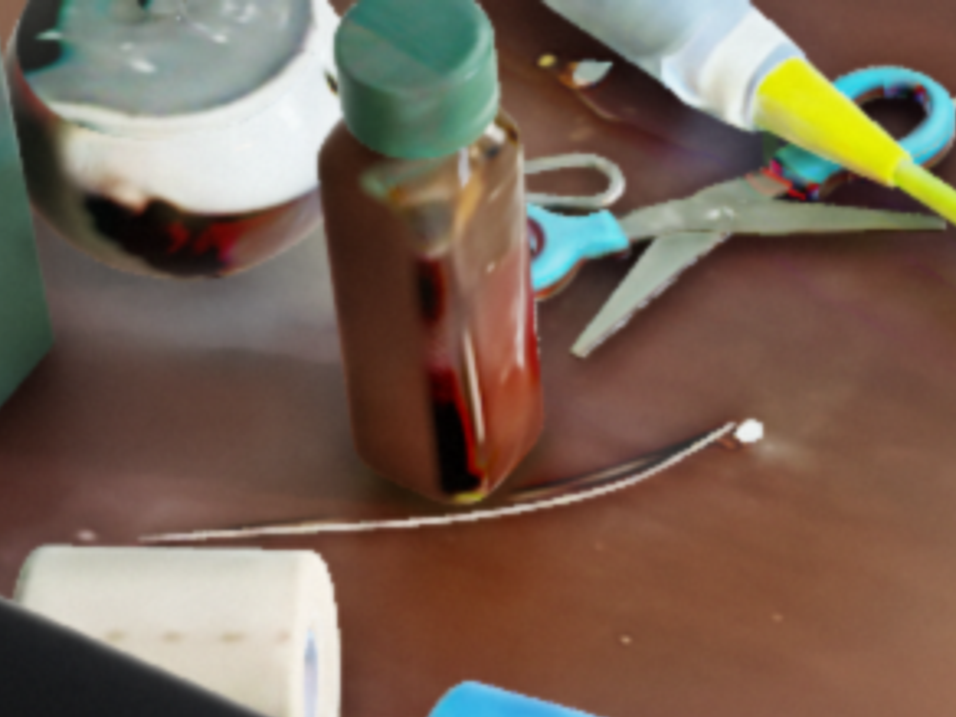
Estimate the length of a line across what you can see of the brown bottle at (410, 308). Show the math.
Physical size ~ 4.5 cm
Opposite edges: (337, 315), (532, 298)
Size in the image = sqrt((532 - 337)**2 + (315 - 298)**2) = 196 px
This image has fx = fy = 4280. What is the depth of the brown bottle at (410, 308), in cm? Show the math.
Depth = focal length * physical size / size in the image = 4280 * 4.5 / 196 = 98.3 cm
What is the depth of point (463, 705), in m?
0.918
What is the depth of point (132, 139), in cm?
102.0
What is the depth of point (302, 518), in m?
1.016
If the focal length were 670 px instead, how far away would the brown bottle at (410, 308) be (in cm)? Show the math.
Depth = focal length * physical size / size in the image = 670 * 4.5 / 196 = 15.4 cm
